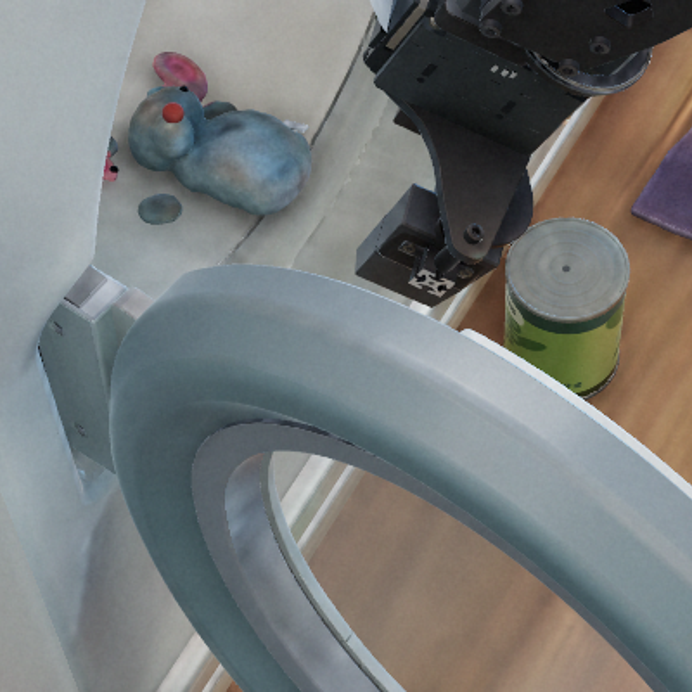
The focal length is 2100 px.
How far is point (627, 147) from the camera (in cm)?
83.0
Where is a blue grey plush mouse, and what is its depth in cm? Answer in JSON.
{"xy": [241, 161], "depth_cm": 67.7}
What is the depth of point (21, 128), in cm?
43.8
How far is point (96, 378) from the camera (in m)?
0.51
